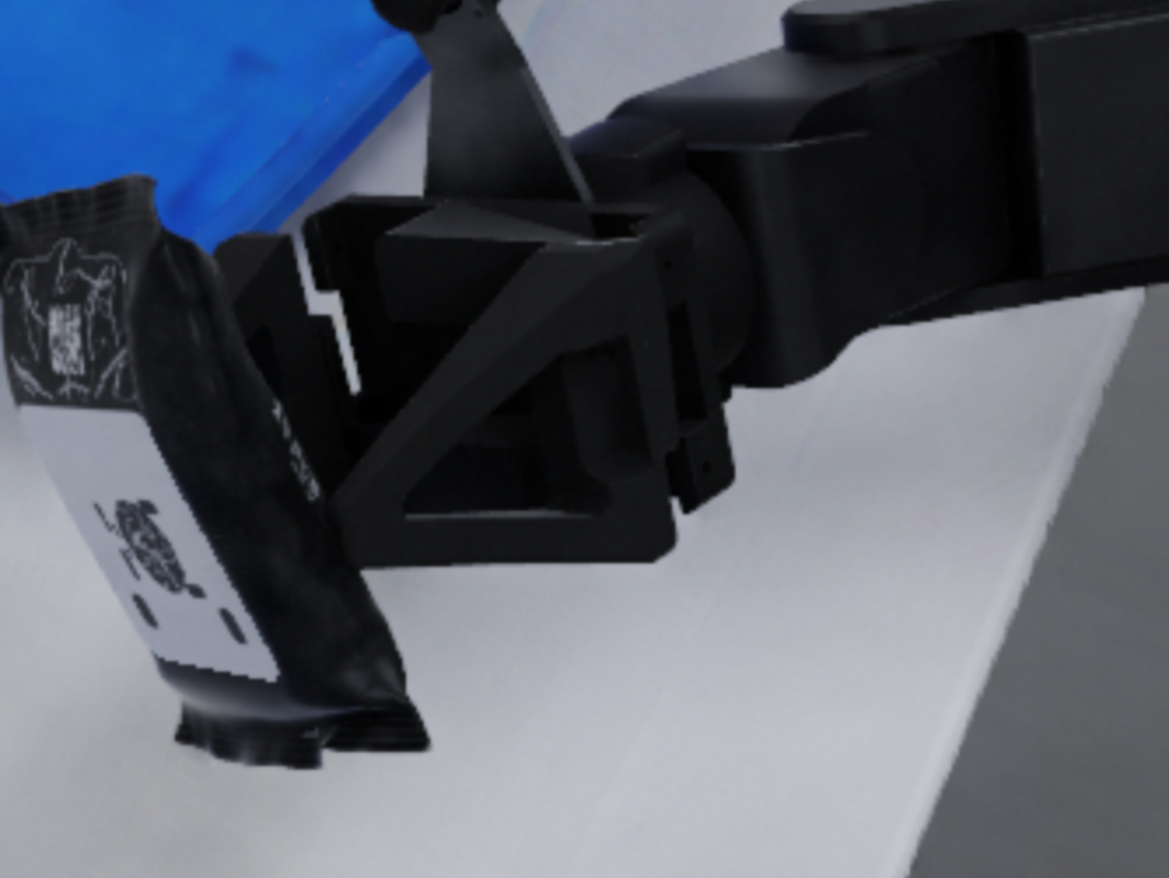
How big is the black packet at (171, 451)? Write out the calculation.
Physical size ≈ 12.9 cm
Edge pixels: (48, 192), (321, 767)
Apparent size = √((321 − 48)² + (767 − 192)²) = 637 px
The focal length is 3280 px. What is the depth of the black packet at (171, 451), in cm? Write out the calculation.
Depth = focal length × physical size ÷ apparent size = 3280 × 12.9 ÷ 637 = 66.4 cm
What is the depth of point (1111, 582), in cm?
177.4
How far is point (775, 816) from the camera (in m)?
0.885
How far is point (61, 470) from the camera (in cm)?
67.1
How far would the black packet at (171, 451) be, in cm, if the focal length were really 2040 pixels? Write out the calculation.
Depth = focal length × physical size ÷ apparent size = 2040 × 12.9 ÷ 637 = 41.3 cm
